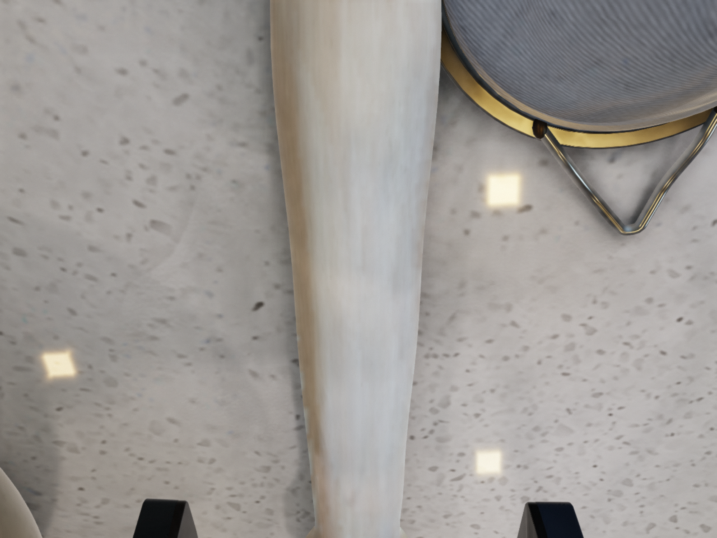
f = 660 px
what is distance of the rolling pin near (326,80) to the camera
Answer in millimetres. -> ~126 millimetres
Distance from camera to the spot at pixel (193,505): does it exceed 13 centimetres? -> Yes
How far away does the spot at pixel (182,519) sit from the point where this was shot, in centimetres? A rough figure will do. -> ~10 centimetres
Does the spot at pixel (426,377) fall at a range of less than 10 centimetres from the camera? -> No
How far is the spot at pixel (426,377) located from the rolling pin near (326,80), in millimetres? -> ~114 millimetres
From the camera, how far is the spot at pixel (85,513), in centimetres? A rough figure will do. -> ~24 centimetres
